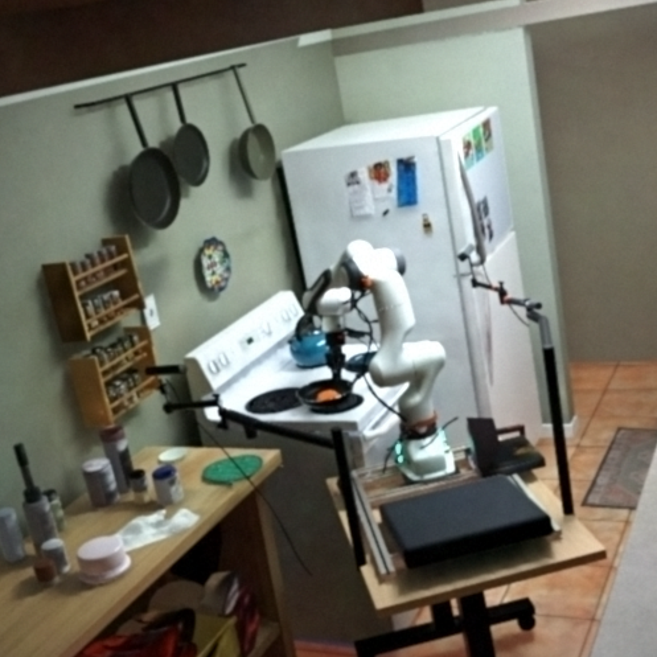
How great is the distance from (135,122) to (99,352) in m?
0.785

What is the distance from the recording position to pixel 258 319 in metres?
4.065

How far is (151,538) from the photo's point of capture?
2.934 metres

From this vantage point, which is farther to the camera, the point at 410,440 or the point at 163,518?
the point at 410,440

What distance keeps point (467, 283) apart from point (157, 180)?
1.331 metres

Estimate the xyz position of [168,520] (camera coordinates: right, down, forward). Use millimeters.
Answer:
(-460, 551, 3018)

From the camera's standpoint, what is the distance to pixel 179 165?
3.758 meters

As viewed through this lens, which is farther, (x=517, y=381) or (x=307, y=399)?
(x=517, y=381)

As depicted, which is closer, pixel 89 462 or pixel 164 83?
pixel 89 462

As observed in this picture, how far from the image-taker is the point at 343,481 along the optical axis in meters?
2.817

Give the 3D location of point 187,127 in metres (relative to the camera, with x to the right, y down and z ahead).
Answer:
(-0.512, -0.727, 3.803)

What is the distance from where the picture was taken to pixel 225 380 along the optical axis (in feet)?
12.362

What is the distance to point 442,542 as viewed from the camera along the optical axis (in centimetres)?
271.4

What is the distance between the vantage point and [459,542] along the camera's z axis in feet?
8.906

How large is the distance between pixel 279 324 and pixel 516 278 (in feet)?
4.037

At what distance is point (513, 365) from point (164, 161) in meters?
1.882

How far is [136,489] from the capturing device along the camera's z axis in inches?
124.57
